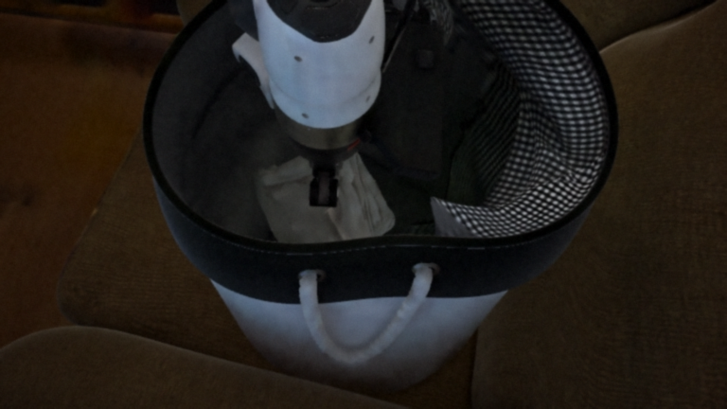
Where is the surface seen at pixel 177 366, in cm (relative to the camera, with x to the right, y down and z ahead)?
(-19.4, 16.9, 68.4)

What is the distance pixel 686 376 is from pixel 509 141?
301mm

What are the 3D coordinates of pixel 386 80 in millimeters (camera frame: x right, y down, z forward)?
(20, -108, 567)

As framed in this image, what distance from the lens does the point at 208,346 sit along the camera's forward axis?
908mm

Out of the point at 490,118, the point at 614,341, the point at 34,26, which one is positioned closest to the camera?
the point at 614,341

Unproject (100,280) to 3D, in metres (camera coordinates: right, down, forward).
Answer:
(-0.366, 0.106, 0.913)

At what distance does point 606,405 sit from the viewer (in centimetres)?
59.5

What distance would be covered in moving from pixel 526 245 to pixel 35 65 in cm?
148.2

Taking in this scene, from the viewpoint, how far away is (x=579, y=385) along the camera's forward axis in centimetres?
62.6

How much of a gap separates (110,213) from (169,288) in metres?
0.15

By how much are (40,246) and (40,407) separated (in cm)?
93.3

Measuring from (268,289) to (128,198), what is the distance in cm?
50.7

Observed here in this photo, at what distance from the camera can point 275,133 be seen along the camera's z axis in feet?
2.57

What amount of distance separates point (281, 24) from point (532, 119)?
30.4 centimetres

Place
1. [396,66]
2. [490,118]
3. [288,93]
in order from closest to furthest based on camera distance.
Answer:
[288,93] → [396,66] → [490,118]

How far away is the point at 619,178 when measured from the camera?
2.286ft

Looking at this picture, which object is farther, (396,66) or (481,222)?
(396,66)

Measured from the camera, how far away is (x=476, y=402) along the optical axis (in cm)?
86.0

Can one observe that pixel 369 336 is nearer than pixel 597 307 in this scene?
No

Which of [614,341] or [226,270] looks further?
[614,341]

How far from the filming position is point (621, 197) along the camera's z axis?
2.247 feet

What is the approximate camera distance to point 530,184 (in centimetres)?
58.0

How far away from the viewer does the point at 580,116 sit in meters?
0.59
